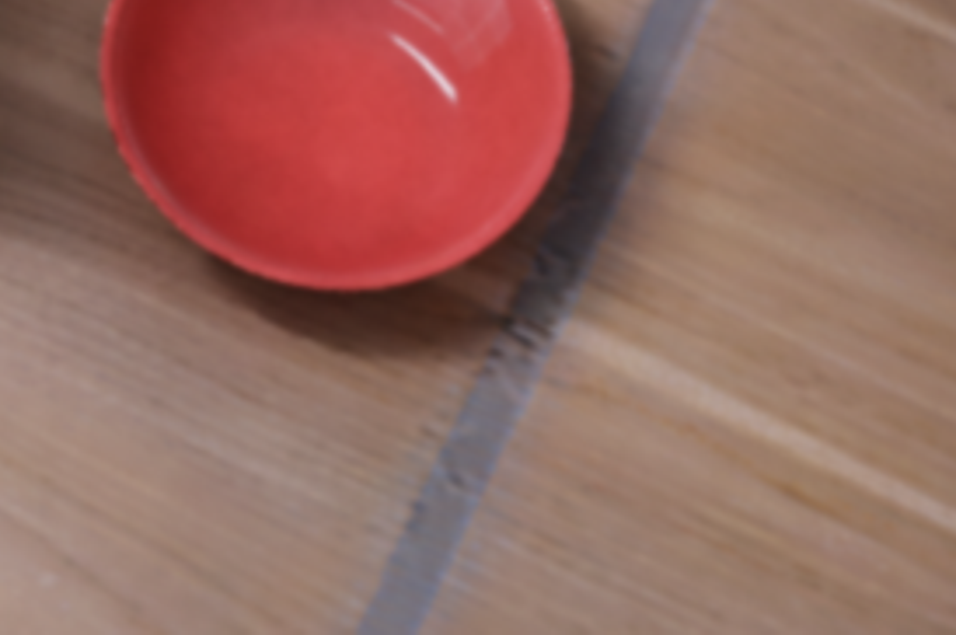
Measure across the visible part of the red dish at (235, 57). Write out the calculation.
Actual span ≈ 16.2 cm
Edge pixels: (102, 75), (571, 75)
Span in pixels = 571 - 102 = 469 px
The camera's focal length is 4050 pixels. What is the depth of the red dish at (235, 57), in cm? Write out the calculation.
Distance = focal length · actual span / span in pixels = 4050 · 16.2 / 469 = 139.9 cm
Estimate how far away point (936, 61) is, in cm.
146.3
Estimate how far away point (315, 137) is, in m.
1.44
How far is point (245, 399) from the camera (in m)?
1.40
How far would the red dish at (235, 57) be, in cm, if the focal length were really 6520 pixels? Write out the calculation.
Distance = focal length · actual span / span in pixels = 6520 · 16.2 / 469 = 225.2 cm
